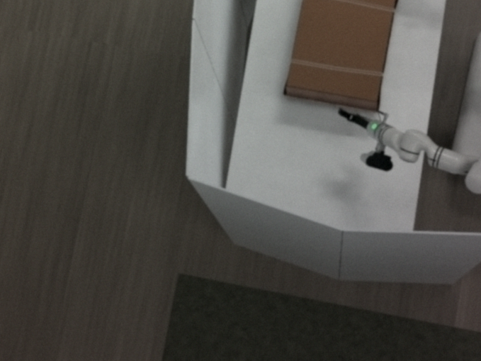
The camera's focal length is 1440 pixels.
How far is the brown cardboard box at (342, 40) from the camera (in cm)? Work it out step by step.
Actual span ≈ 28.6 cm
Endpoints: (296, 32), (388, 49)
Span in pixels = √((388 - 296)² + (49 - 32)²) = 94 px
Depth = focal length × actual span / span in pixels = 1440 × 28.6 / 94 = 438.1 cm
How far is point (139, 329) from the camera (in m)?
5.25
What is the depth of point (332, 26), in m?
4.47
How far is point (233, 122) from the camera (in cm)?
510.1
